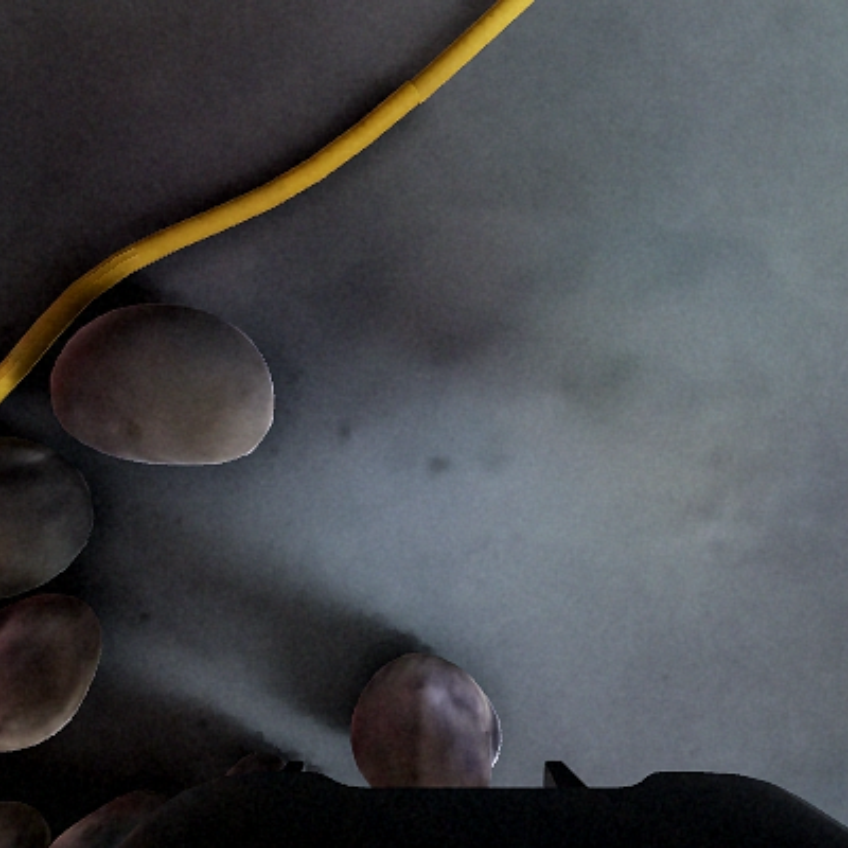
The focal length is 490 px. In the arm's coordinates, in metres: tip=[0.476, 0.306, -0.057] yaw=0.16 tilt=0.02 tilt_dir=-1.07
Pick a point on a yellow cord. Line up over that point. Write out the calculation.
Yellow cord: at (355, 143)
Where the gripper would land: (420, 701)
Error right in the picture ≈ -0.017 m
Error up in the picture ≈ 0.158 m
Picture right, in the arm's axes = (cos(yaw), sin(yaw)) = (cos(0.16), sin(0.16)) = (0.987, 0.159)
Picture up, in the arm's axes = (-sin(yaw), cos(yaw)) = (-0.159, 0.987)
Move = error right × picture right + error up × picture up = -0.017 × (0.987, 0.159) + 0.158 × (-0.159, 0.987) = (-0.042, 0.153) m
Goal = tip + move = (0.476, 0.306) + (-0.042, 0.153) = (0.434, 0.459) m
Length of the move = √((-0.042)² + 0.153²) = 0.159 m
Lined up to begin with (within 0.02 m)? 0.159 ≥ 0.02, so no
